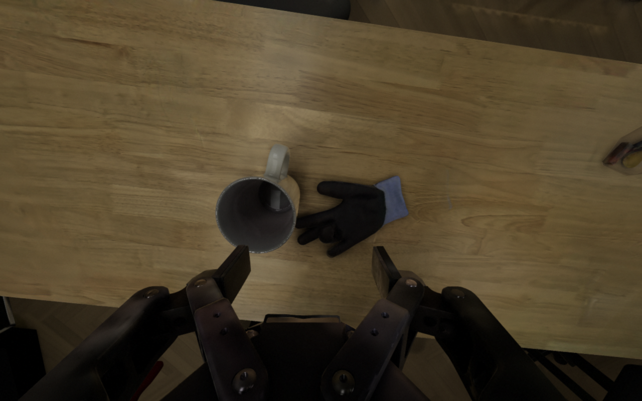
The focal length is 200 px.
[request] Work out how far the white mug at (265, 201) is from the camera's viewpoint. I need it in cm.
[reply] 32.9
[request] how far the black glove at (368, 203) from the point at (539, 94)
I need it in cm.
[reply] 30.0
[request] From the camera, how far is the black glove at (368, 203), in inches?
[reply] 12.7
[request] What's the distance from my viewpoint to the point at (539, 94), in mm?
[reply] 303
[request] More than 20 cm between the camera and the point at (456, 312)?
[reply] no
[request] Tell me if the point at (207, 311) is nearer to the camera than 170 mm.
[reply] yes
